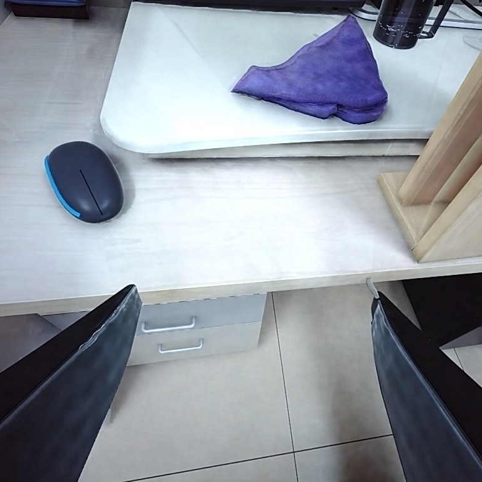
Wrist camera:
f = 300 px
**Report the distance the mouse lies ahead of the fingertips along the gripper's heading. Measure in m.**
0.20

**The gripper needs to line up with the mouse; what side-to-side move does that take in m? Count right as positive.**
-0.17

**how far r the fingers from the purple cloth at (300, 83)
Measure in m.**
0.31

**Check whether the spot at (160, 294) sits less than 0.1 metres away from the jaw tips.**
No

